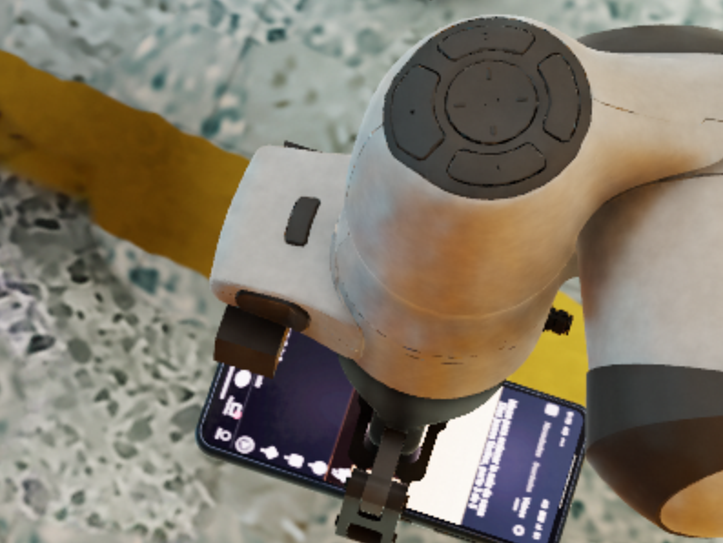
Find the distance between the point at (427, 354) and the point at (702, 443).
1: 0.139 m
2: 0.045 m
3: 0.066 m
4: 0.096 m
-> 1
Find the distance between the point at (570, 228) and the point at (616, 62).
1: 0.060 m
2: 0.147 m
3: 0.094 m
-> 1
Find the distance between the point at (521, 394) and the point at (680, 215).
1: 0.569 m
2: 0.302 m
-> 2
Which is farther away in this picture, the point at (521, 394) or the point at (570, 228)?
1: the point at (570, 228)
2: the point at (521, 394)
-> 2
